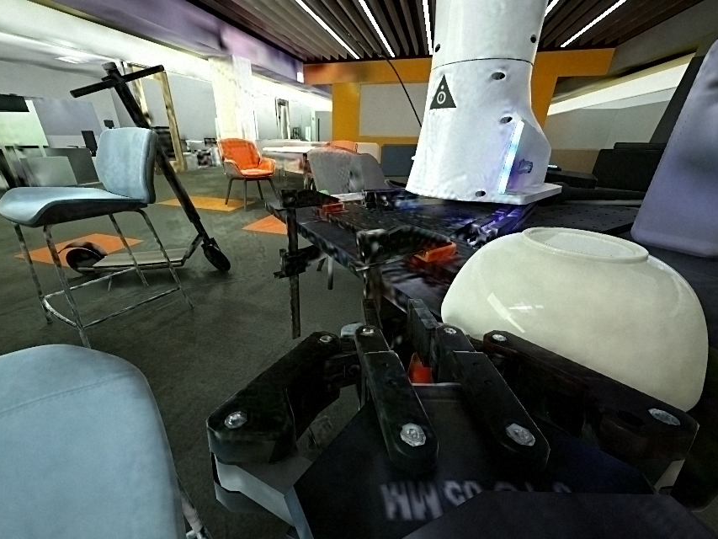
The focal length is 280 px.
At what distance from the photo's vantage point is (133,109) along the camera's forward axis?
130.4cm

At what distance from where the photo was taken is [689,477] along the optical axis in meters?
0.112

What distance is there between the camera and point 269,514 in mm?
721

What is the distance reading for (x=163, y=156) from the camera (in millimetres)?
1458

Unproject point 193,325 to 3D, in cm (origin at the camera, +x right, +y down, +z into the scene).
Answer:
(-85.7, 28.8, 140.5)

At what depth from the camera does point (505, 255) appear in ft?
0.546

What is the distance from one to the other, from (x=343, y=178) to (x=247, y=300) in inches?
35.08

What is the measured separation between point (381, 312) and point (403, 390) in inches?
12.65

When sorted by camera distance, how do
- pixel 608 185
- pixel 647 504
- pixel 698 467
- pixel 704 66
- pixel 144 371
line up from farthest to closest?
pixel 144 371, pixel 608 185, pixel 704 66, pixel 698 467, pixel 647 504

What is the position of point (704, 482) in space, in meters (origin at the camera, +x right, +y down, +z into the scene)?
(0.123, 0.077, 0.110)

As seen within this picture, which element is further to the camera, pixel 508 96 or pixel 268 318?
pixel 268 318

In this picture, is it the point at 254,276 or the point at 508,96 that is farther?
the point at 254,276

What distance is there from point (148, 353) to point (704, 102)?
1.652 m

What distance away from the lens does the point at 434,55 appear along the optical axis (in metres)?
0.336

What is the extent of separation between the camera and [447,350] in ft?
0.365

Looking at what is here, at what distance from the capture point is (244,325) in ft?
4.688

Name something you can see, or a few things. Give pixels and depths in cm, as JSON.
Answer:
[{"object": "scooter", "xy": [213, 257], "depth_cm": 186.8}, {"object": "chair", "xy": [114, 157], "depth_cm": 134.3}]

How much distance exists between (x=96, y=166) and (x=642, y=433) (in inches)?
78.73
